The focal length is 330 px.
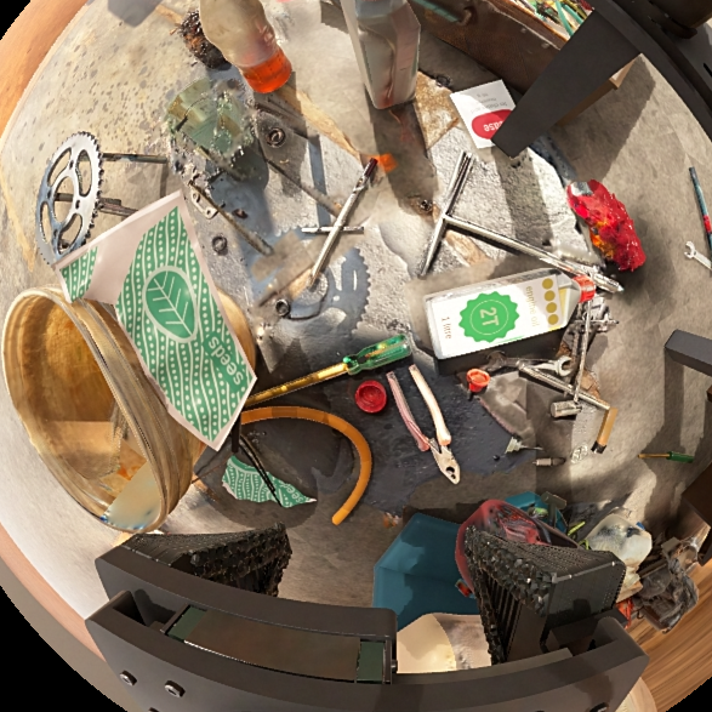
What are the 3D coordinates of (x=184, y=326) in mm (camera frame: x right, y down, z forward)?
(-136, -19, 240)

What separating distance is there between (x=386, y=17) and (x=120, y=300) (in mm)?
331

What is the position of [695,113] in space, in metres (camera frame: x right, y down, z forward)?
(0.192, -0.133, 0.076)

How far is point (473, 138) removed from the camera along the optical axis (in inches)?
14.05

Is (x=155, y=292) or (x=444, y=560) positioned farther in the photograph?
(x=444, y=560)

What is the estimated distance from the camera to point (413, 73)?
0.909 ft

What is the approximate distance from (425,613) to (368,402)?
0.408 metres

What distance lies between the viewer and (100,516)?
274mm

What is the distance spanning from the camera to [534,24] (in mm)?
189

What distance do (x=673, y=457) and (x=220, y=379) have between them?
79.6cm

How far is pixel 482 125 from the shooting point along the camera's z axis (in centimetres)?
34.5

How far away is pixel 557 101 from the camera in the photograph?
0.621 ft

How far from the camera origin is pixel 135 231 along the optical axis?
21.7 centimetres

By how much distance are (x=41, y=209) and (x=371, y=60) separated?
472mm

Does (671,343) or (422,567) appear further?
(422,567)

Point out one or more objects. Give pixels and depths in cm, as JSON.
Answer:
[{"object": "yellowed bucket", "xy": [100, 386], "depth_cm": 38.6}, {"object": "metal sprocket", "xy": [81, 148], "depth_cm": 25.3}, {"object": "long green-handled screwdriver", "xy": [391, 347], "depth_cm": 42.5}, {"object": "white oil bottle", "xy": [506, 302], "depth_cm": 36.4}]

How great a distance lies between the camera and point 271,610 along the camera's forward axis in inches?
1.99

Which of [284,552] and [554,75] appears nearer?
[284,552]
